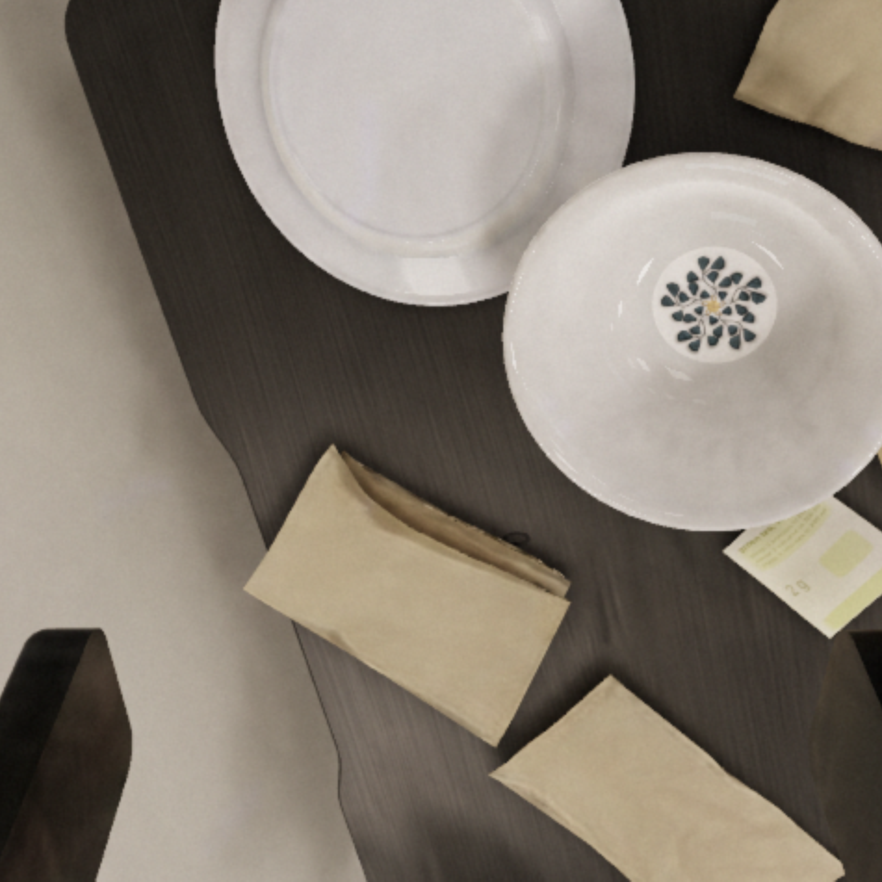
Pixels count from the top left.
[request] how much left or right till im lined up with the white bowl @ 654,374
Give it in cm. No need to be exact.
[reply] Best guess: 9 cm right.
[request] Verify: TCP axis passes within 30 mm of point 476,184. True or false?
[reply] false
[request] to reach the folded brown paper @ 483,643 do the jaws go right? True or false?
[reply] true
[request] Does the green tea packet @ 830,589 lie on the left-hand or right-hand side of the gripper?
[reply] Looks like right.
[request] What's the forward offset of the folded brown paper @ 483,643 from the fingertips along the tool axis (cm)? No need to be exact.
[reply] The folded brown paper @ 483,643: 30 cm.
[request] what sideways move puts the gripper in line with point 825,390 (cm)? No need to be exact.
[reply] Close to 15 cm right.
